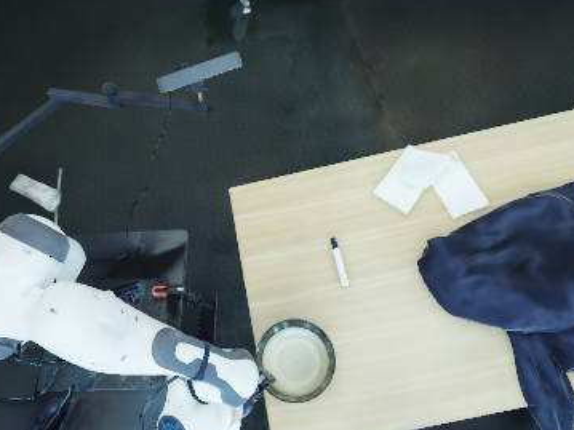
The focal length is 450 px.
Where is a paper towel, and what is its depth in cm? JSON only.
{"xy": [392, 189], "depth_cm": 134.1}
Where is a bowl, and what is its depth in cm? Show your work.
Location: (307, 366)
Edge pixels: (280, 321), (312, 399)
Size in the image = √((312 − 280)² + (399 − 321)²) = 84 px
Physical size ≈ 20.1 cm
Distance from the camera = focal length × physical size / size in the image = 450 × 20.1 / 84 = 107.7 cm
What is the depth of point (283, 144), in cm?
236.5
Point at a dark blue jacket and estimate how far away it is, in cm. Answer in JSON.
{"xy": [542, 266], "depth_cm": 113.8}
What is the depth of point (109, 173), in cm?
243.5
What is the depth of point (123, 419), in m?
1.177
